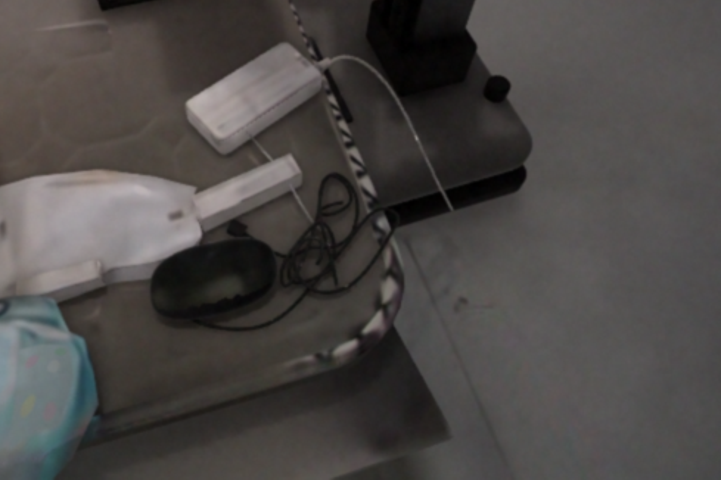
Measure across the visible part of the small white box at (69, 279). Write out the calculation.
Actual span ≈ 7.5 cm
Opposite edges: (16, 293), (101, 272)
Apparent span = √((101 - 16)² + (293 - 272)²) = 88 px
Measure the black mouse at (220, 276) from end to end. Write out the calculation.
Actual span ≈ 11.8 cm
Opposite edges: (149, 293), (276, 264)
Apparent span = √((276 - 149)² + (293 - 264)²) = 130 px
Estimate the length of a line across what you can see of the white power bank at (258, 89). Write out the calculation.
Actual span ≈ 7.4 cm
Opposite edges: (243, 66), (279, 119)
Apparent span = √((279 - 243)² + (119 - 66)²) = 64 px
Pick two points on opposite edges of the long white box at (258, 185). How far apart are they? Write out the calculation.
Actual span ≈ 11.4 cm
Opposite edges: (196, 214), (299, 167)
Apparent span = √((299 - 196)² + (214 - 167)²) = 113 px
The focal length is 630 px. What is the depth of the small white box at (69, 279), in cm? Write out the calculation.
Distance from the camera = focal length × actual span / apparent span = 630 × 7.5 / 88 = 53.7 cm
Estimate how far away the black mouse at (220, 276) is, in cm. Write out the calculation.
Distance from the camera = focal length × actual span / apparent span = 630 × 11.8 / 130 = 57.2 cm
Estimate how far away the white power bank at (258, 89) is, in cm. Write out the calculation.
Distance from the camera = focal length × actual span / apparent span = 630 × 7.4 / 64 = 72.8 cm
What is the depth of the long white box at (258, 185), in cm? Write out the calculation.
Distance from the camera = focal length × actual span / apparent span = 630 × 11.4 / 113 = 63.6 cm
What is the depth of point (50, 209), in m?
0.62
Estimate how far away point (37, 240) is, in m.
0.60
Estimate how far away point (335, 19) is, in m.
1.16
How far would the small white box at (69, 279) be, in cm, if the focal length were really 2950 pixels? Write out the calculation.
Distance from the camera = focal length × actual span / apparent span = 2950 × 7.5 / 88 = 251.4 cm
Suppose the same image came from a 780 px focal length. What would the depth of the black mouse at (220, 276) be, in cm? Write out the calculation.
Distance from the camera = focal length × actual span / apparent span = 780 × 11.8 / 130 = 70.8 cm
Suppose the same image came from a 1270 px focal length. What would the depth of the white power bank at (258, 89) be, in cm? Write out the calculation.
Distance from the camera = focal length × actual span / apparent span = 1270 × 7.4 / 64 = 146.8 cm
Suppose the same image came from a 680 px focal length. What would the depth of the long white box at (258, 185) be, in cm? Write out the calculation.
Distance from the camera = focal length × actual span / apparent span = 680 × 11.4 / 113 = 68.6 cm
